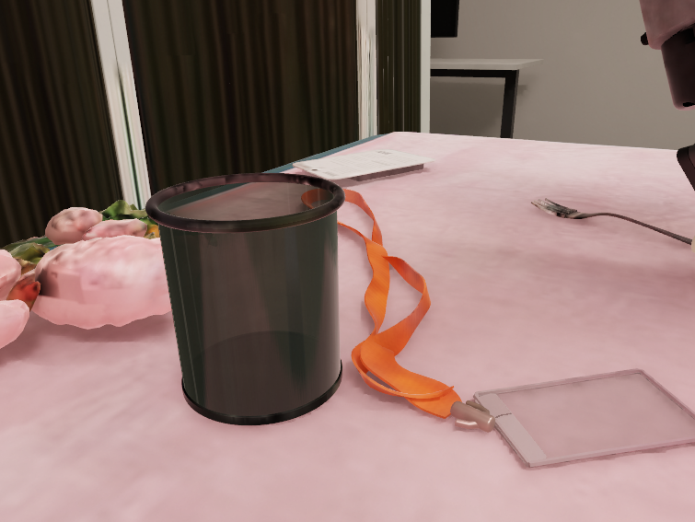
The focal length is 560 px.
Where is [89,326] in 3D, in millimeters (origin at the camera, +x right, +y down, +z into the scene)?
(-149, 38, 321)

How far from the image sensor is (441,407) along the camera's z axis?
26.7cm

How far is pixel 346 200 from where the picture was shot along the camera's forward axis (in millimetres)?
616

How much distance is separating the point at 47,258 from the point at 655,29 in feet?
1.361

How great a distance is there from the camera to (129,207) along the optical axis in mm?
419

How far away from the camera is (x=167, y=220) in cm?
22.8

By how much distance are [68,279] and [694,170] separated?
38.2 cm

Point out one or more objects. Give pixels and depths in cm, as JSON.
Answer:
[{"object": "dark grey pen cup", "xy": [286, 346], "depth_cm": 25.0}, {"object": "orange lanyard", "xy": [637, 400], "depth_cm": 27.2}, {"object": "fork", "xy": [552, 211], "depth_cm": 55.9}, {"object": "white flat package", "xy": [352, 169], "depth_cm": 70.2}]

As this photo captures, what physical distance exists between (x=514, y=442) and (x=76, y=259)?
0.247 m

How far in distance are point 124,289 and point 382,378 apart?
14.9cm

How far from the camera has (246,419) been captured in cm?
25.9

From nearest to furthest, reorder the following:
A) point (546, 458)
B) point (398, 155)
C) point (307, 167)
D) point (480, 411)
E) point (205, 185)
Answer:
point (546, 458), point (480, 411), point (205, 185), point (307, 167), point (398, 155)

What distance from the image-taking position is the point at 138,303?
0.311 meters

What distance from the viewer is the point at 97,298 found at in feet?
1.009

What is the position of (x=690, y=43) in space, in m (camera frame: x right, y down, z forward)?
(0.222, -0.140, 0.360)

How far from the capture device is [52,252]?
321 millimetres

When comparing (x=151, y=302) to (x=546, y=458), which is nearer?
(x=546, y=458)

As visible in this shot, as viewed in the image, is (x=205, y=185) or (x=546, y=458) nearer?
(x=546, y=458)
